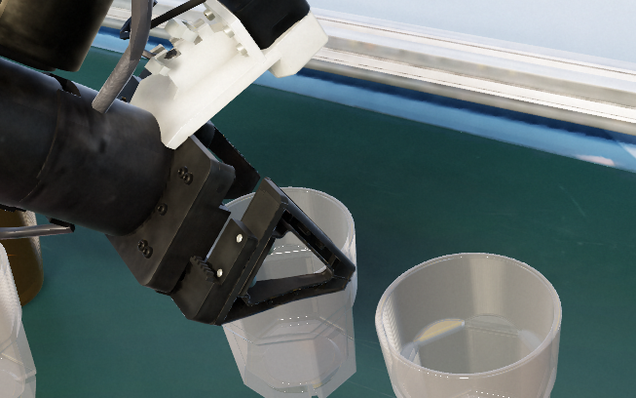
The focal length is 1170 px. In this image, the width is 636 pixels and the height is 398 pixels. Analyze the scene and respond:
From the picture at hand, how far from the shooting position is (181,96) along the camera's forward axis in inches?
20.81

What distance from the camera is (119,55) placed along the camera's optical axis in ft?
3.193

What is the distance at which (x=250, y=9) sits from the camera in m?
0.513

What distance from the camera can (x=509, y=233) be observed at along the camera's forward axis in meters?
0.714

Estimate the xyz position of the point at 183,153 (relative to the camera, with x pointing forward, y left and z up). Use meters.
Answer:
(0.517, 0.059, 0.020)

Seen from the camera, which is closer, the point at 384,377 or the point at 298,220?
the point at 298,220

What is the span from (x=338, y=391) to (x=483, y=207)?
0.570 ft

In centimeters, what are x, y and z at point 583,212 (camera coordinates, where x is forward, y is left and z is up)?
(72.0, -16.3, -0.8)

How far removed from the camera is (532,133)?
78.3 cm

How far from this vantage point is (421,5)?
30.08 inches

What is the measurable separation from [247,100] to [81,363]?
0.280 meters

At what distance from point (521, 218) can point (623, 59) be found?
11.3cm

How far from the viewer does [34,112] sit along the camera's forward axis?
1.567 ft

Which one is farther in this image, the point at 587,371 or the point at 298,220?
the point at 587,371

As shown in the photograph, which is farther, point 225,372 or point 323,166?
point 323,166

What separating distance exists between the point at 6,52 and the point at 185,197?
0.098 m

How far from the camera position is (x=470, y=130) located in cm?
81.5
